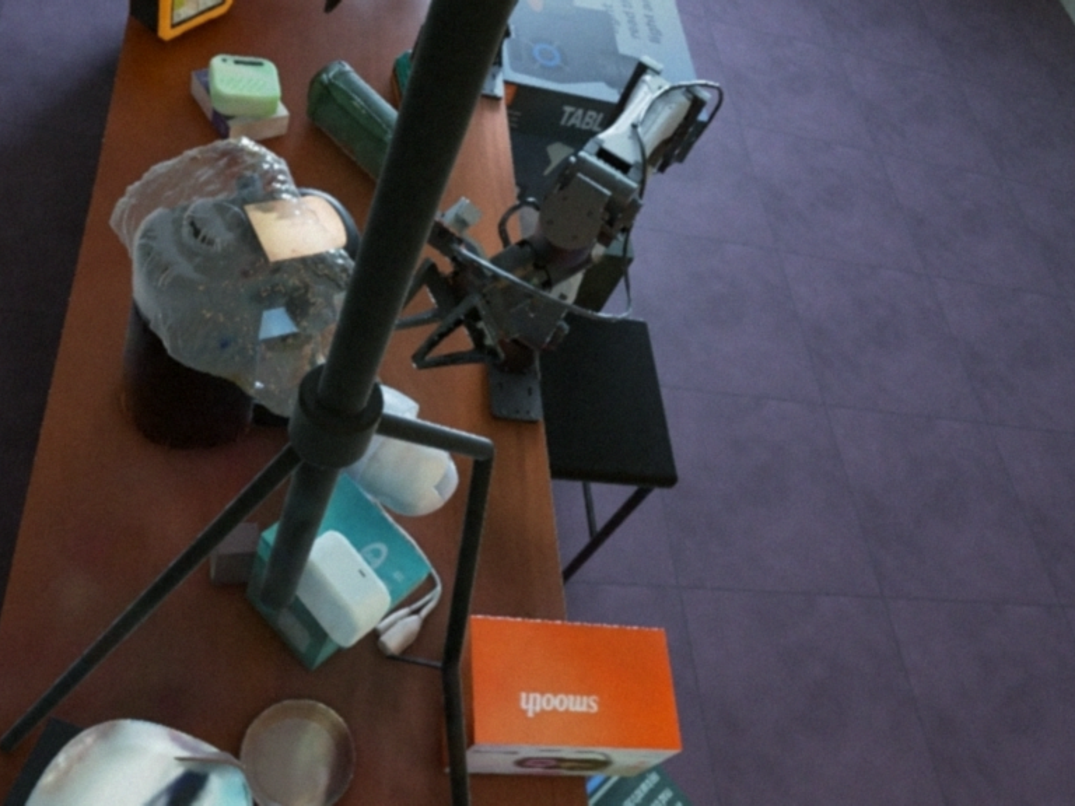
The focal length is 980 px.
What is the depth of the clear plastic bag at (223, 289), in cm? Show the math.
Real size ≈ 18.7 cm
Endpoints: (158, 335), (320, 223)
Size in pixels = √((320 − 158)² + (335 − 223)²) = 197 px
Depth = focal length × real size / size in pixels = 980 × 18.7 / 197 = 93.0 cm
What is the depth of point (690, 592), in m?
2.41
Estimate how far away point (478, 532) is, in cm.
81.9
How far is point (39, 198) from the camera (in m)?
2.46
